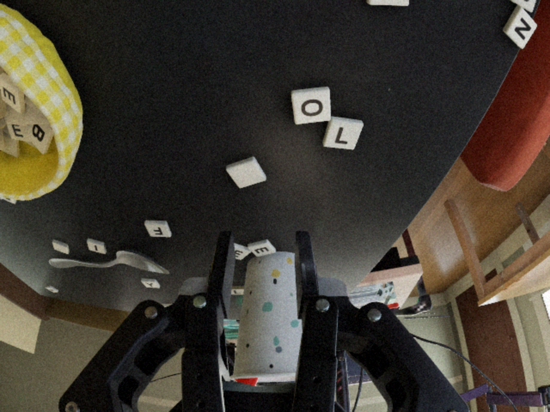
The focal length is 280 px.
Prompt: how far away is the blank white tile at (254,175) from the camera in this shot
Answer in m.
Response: 0.168m

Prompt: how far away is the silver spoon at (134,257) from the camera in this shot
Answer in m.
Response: 0.252m

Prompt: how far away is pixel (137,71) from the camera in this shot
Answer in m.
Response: 0.114m

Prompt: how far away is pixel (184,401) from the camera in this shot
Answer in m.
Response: 0.063m

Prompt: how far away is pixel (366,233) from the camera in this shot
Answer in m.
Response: 0.235m

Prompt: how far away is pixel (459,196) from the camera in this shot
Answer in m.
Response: 1.612m

